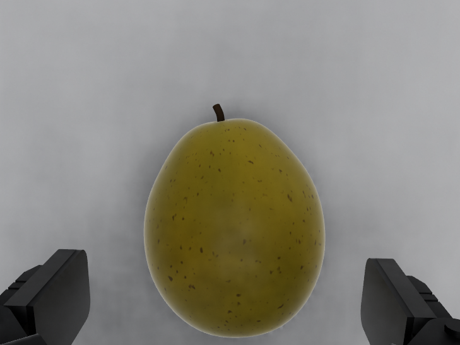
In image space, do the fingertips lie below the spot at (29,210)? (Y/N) Y
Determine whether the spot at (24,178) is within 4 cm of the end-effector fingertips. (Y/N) N
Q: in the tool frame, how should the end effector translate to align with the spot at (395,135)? right 6.0 cm, then up 3.7 cm
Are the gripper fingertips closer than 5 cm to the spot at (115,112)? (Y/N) N
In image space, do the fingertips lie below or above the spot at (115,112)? below
